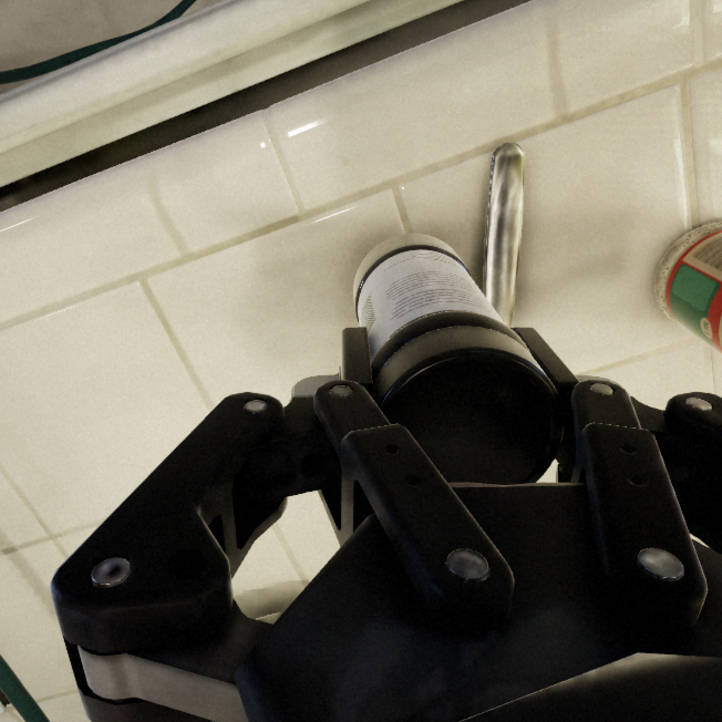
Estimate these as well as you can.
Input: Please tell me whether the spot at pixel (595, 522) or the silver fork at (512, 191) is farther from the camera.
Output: silver fork at (512, 191)
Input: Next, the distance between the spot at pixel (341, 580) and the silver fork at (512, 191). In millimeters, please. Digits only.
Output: 184
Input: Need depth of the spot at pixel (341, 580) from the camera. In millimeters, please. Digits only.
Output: 83
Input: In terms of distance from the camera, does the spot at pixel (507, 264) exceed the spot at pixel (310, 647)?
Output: Yes.
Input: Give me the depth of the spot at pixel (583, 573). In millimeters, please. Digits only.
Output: 84
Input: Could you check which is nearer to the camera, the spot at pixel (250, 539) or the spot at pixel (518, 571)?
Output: spot at pixel (518, 571)
